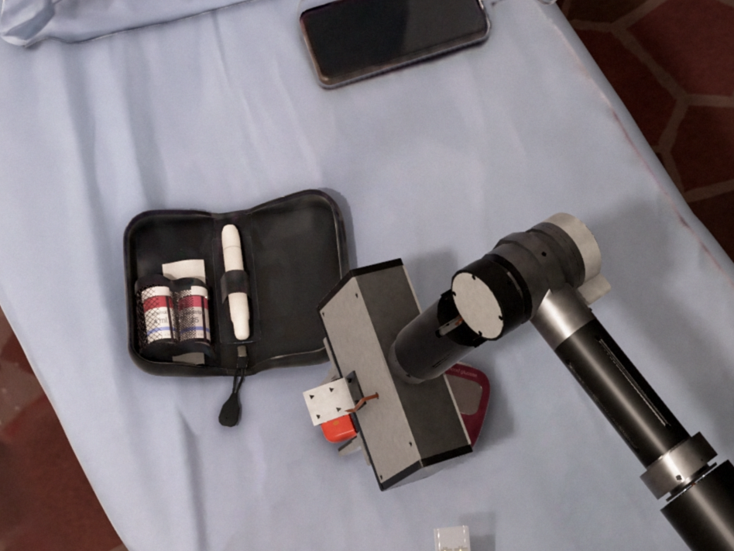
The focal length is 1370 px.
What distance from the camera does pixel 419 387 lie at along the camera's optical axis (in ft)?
3.24

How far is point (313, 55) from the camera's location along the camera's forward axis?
1274 mm

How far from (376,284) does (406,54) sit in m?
0.35

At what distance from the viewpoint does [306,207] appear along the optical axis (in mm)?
1211

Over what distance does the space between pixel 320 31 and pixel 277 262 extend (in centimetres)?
23.5

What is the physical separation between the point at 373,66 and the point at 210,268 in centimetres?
24.7

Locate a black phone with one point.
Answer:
(423, 13)

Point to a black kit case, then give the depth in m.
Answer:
(298, 263), 1.194 m

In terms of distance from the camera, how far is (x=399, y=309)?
3.295ft

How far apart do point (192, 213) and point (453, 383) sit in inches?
10.65

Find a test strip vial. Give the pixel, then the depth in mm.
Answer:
(199, 298), 1158 mm

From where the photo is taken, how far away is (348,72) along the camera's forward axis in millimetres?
1269

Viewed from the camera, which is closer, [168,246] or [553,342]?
[553,342]

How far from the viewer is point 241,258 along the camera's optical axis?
1.19 m

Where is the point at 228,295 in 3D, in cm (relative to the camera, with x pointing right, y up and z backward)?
(-12.0, -1.7, -118.8)

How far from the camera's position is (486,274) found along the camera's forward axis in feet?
2.82

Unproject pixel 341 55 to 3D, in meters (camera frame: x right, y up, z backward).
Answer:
(-0.023, 0.204, -1.275)

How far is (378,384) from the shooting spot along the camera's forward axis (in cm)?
100.1

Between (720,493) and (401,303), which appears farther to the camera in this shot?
(401,303)
